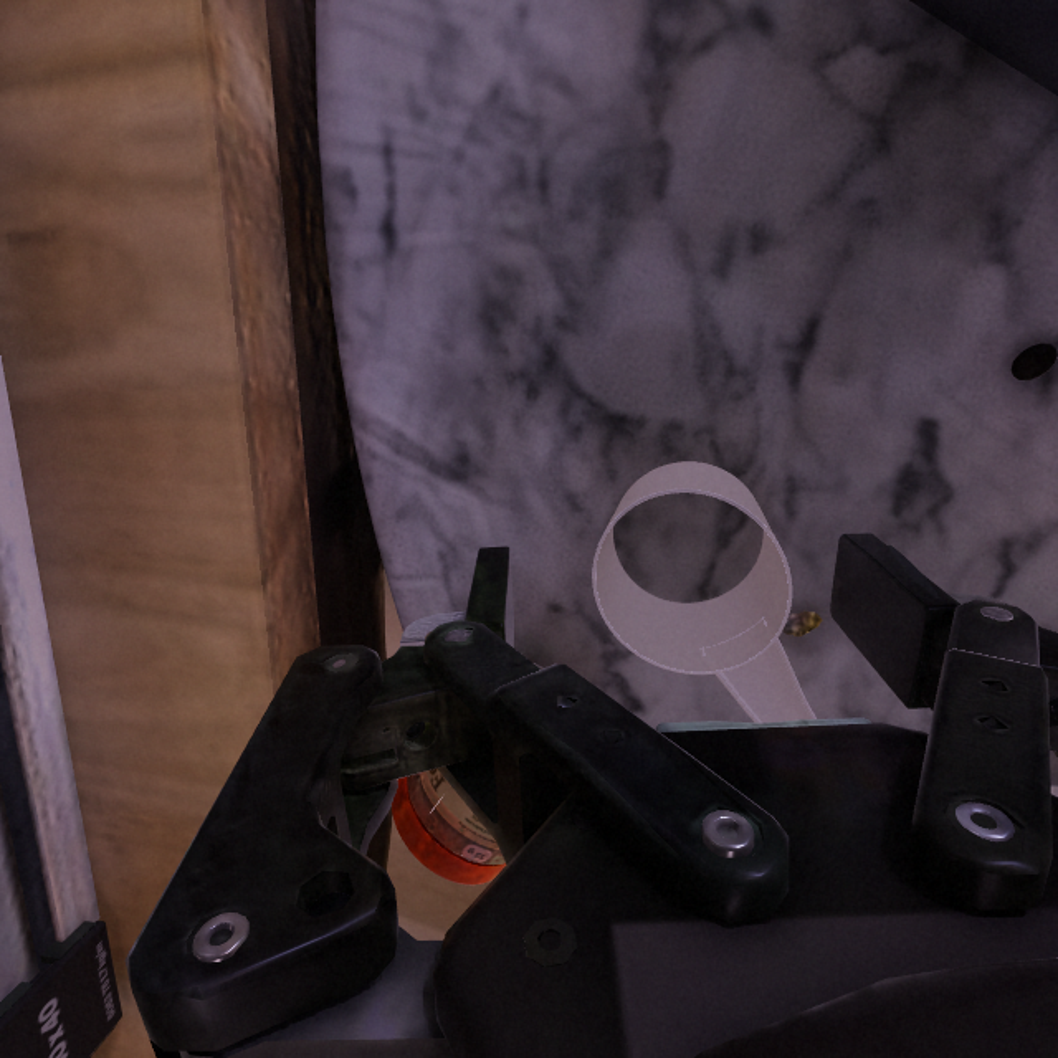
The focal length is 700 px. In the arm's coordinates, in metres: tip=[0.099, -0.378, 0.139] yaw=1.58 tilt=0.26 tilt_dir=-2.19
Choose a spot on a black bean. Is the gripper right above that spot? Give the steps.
Black bean: at (1030, 359)
Where the gripper would land: (666, 526)
Error right in the image ≈ 0.089 m
Error up in the image ≈ 0.044 m
Image right, in the arm's axes = (cos(yaw), sin(yaw)) = (cos(1.58), sin(1.58)) = (-0.009, 1.000)
Image up, in the arm's axes = (-sin(yaw), cos(yaw)) = (-1.000, -0.009)
Move = error right × image right + error up × image up = 0.089 × (-0.009, 1.000) + 0.044 × (-1.000, -0.009) = (-0.045, 0.089) m
Goal = tip + move = (0.099, -0.378) + (-0.045, 0.089) = (0.054, -0.289) m
Length of the move = √((-0.045)² + 0.089²) = 0.100 m
Lined up (within 0.02 m)? 0.100 ≥ 0.02, so no
